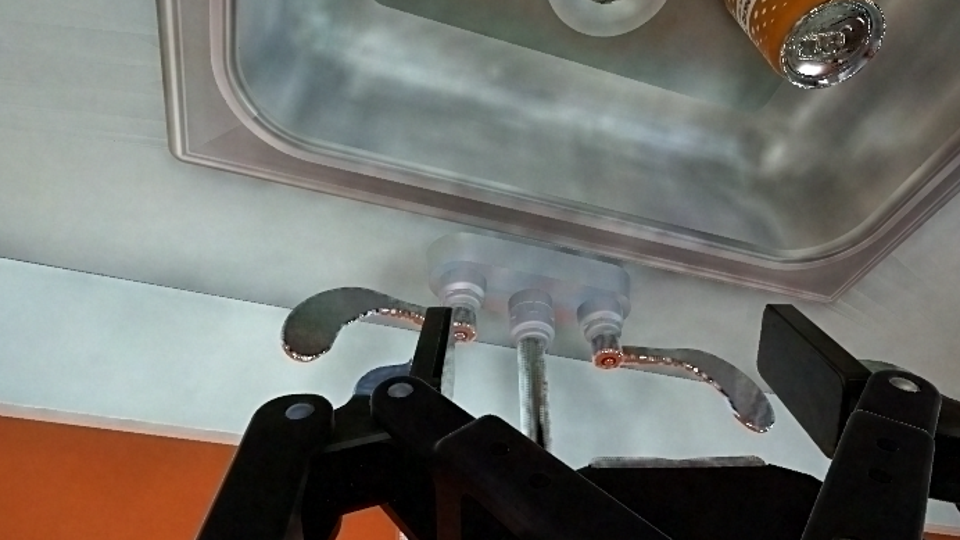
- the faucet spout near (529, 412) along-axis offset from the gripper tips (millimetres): 129
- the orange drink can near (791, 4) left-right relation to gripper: right
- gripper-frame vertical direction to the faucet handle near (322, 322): down
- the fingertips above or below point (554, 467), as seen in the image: above
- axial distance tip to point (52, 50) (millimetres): 155
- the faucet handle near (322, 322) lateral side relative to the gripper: left
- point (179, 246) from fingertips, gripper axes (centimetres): left by 24.7, down by 5.4, forward by 21.8
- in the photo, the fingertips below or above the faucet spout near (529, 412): above
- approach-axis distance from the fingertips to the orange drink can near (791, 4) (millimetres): 170
